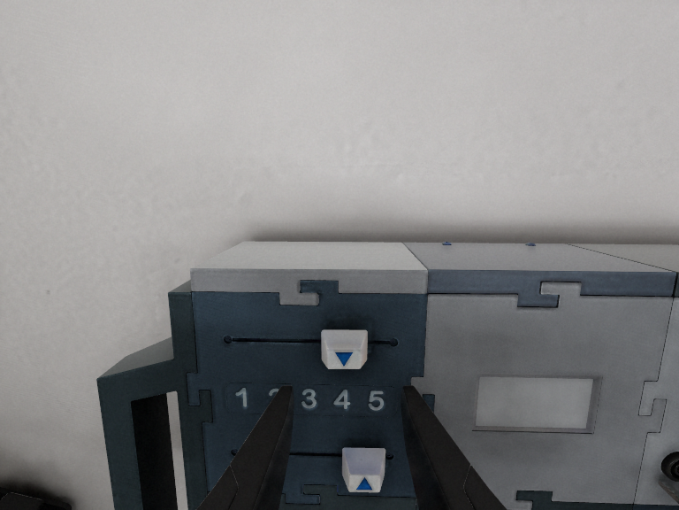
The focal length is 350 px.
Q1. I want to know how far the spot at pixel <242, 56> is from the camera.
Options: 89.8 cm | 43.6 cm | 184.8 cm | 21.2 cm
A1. 21.2 cm

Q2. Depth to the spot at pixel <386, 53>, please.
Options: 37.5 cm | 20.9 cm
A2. 20.9 cm

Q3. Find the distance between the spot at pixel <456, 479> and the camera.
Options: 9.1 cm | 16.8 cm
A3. 9.1 cm

